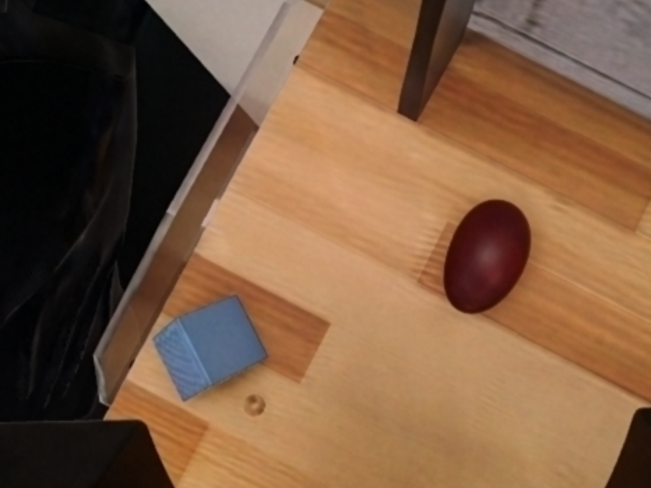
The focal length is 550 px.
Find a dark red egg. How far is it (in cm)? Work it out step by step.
Location: (477, 248)
Edge pixels: (464, 313), (509, 201)
Size in the image = √((509 - 464)² + (313 - 201)²) = 121 px
Physical size ≈ 4.9 cm
Depth = focal length × physical size / size in the image = 550 × 4.9 / 121 = 22.3 cm
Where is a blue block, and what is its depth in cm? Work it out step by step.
Location: (189, 347)
Edge pixels: (164, 367), (251, 324)
Size in the image = √((251 - 164)² + (367 - 324)²) = 97 px
Physical size ≈ 3.9 cm
Depth = focal length × physical size / size in the image = 550 × 3.9 / 97 = 22.1 cm
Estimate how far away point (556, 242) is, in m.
0.230
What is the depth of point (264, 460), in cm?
22.5
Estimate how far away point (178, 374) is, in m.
0.220
